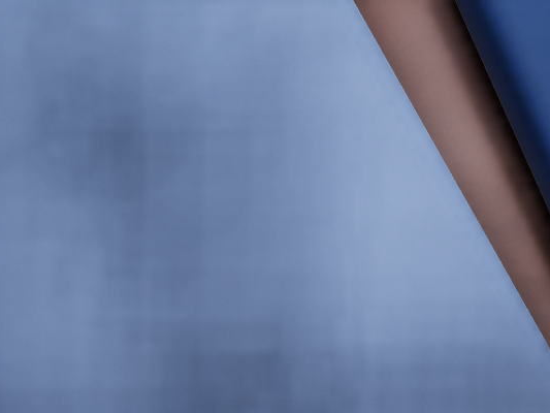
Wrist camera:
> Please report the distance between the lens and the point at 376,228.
3.1 inches.
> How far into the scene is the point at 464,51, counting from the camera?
I'd estimate 3.4 inches.
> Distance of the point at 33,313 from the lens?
The depth is 3.1 inches.
